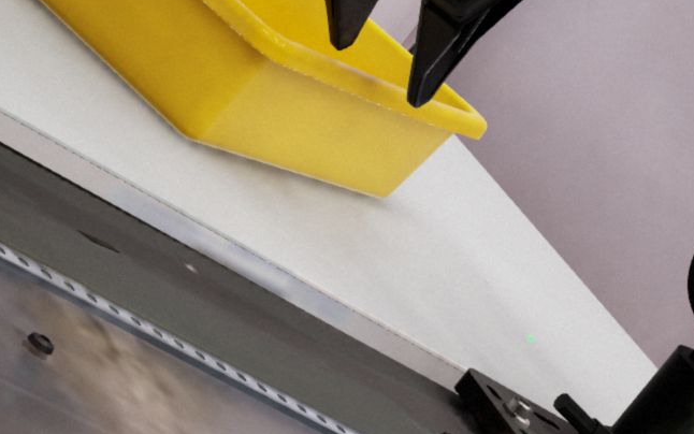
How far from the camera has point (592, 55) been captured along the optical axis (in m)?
1.842

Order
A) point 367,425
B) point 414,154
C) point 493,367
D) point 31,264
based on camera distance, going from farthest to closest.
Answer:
point 414,154, point 493,367, point 367,425, point 31,264

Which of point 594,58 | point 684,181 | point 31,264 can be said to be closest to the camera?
point 31,264

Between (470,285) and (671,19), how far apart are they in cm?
47.0

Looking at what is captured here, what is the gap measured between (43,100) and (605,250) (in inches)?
27.43

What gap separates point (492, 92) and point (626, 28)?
0.125 meters

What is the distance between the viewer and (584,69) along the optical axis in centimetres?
184.1

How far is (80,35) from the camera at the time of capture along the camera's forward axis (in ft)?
4.129

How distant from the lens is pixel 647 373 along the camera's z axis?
4.942 ft

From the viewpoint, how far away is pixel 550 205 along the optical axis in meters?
1.805

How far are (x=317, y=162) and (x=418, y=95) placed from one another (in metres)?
0.085

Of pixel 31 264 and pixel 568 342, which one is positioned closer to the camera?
pixel 31 264

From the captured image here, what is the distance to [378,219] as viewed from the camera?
1.371 metres

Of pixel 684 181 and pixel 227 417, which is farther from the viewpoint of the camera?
pixel 684 181

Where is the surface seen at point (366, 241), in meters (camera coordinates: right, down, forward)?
(0.010, 0.012, 1.307)

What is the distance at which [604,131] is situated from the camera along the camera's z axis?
1.797m

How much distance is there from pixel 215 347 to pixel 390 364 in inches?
6.55

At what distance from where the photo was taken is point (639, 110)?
178.0 cm

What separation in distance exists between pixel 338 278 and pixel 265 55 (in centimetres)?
10.5

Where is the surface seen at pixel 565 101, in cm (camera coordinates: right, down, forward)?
(15.0, -7.9, 184.2)

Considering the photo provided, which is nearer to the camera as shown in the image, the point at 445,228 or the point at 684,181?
the point at 445,228

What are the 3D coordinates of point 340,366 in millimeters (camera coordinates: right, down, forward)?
(-3, 59, 1064)

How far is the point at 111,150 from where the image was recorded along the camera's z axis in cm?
112.0
